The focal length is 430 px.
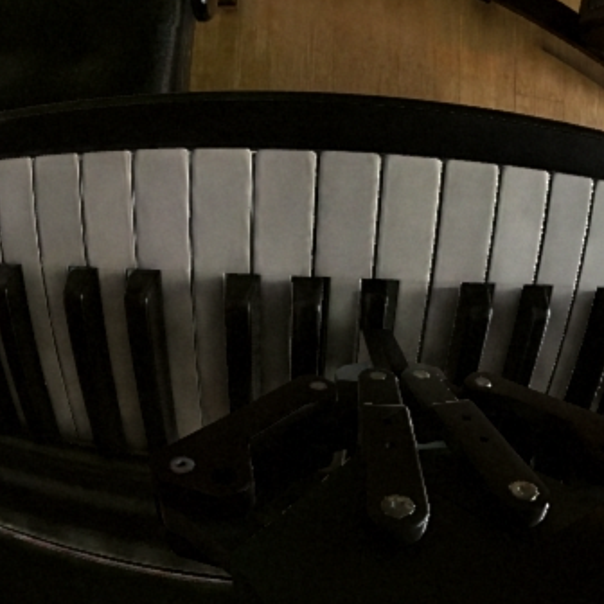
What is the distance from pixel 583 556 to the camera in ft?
0.11

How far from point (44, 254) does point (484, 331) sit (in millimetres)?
188

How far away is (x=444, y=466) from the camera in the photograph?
0.09 m

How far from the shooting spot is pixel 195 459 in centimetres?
8.6

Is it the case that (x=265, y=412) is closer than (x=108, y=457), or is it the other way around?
(x=265, y=412)

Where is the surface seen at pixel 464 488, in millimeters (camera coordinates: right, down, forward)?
(34, 40, 81)

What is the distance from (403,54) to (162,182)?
83.1cm

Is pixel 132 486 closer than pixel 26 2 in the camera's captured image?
Yes

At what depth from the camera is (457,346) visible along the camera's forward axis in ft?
0.55

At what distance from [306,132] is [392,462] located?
0.13m

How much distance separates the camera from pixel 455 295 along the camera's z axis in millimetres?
167

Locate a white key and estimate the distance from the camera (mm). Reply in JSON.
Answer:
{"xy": [288, 227], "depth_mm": 158}

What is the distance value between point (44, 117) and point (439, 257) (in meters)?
0.18

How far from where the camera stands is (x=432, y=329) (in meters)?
0.17

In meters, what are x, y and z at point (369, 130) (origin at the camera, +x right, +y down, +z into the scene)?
(0.027, -0.069, 0.161)

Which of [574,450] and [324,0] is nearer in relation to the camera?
[574,450]

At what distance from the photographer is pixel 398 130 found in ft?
0.53

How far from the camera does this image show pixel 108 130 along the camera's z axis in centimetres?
16.1
